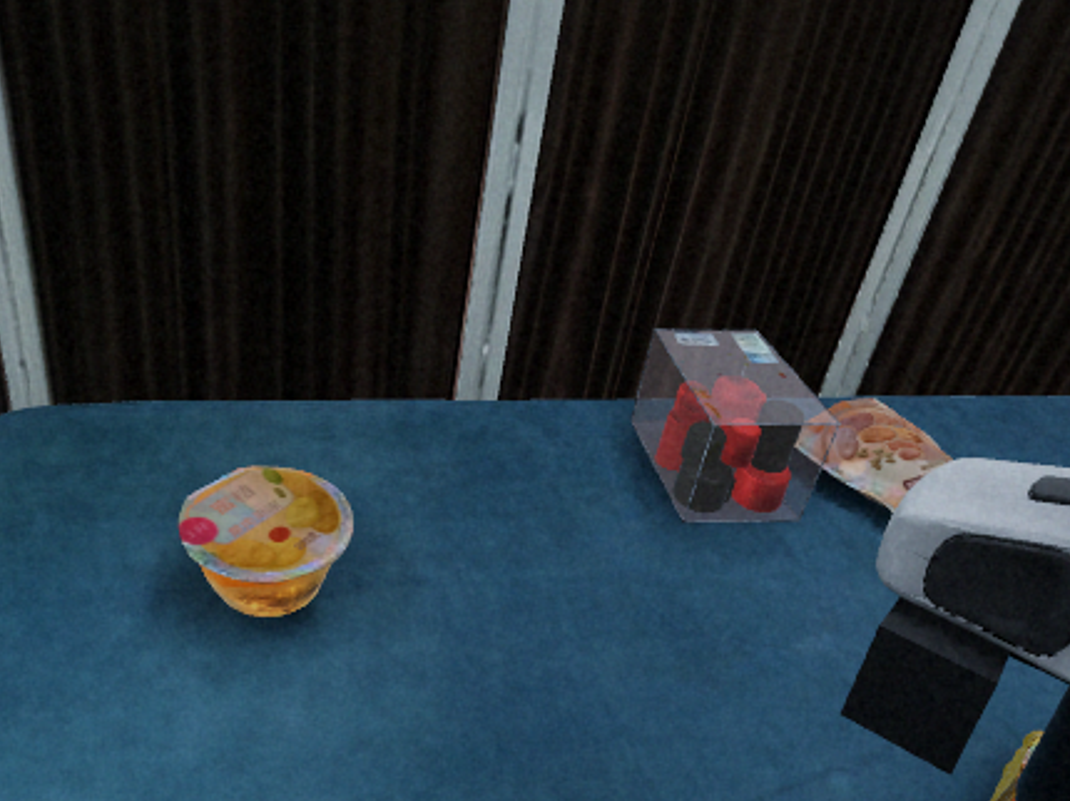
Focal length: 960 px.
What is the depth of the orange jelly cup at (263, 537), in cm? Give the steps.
Physical size: about 8.5 cm
Endpoints: (207, 579), (333, 487)
Apparent size = sqrt((333 - 207)^2 + (579 - 487)^2) = 156 px
Distance from the camera = focal length * physical size / apparent size = 960 * 8.5 / 156 = 52.3 cm
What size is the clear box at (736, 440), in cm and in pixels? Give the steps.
Physical size: about 13.7 cm
Endpoints: (736, 330), (736, 522)
Apparent size = 522 - 330 = 192 px
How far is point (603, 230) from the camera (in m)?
1.158
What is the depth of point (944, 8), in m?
1.105
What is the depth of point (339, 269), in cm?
110.5
